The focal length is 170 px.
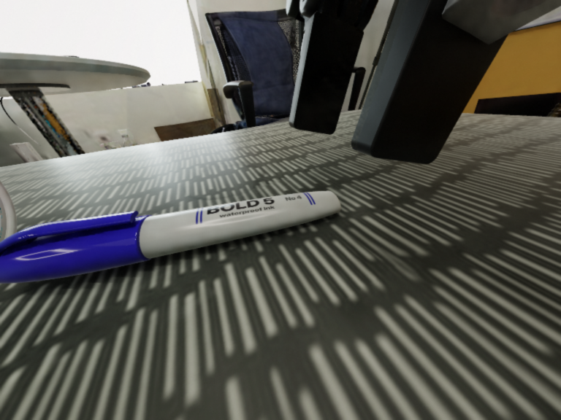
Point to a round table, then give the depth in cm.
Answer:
(90, 76), 41.5 cm

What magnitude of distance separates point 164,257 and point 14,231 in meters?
0.08

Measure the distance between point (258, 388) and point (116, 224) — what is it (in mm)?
70

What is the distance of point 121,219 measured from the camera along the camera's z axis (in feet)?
0.21

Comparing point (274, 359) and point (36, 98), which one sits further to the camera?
point (36, 98)

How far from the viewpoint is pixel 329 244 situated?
0.07m

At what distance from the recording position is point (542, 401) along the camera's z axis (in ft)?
0.11

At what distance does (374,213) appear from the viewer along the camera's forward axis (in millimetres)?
87

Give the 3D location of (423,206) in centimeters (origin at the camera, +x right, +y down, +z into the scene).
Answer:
(7.2, -0.2, 8.8)

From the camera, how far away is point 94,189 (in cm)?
14.4

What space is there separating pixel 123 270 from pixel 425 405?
4.02 inches

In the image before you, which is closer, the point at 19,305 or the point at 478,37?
the point at 478,37

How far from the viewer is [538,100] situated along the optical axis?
3.467 ft

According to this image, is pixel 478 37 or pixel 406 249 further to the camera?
pixel 406 249

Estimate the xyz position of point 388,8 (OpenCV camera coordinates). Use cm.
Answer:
(73.7, -138.1, 118.7)

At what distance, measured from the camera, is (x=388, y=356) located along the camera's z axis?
4.2 cm

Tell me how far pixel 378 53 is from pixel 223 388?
1558mm

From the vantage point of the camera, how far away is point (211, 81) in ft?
4.21
